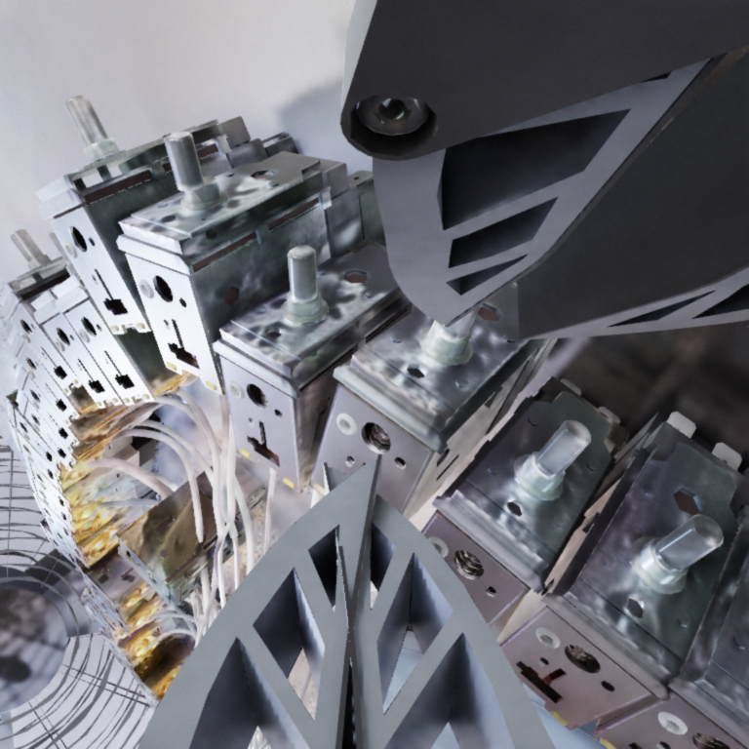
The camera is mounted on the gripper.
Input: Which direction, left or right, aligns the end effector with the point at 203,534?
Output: left
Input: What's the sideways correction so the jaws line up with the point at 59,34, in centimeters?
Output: left by 11.1cm
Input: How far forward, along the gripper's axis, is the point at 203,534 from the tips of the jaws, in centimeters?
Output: around 11.6cm
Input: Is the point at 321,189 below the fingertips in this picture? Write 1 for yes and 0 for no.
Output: 0
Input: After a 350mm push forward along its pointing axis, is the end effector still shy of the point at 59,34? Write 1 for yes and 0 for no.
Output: 0
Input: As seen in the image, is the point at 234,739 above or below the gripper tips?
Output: below
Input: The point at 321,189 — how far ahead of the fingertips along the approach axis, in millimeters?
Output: around 68mm
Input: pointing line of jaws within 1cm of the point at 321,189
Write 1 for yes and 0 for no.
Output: 0
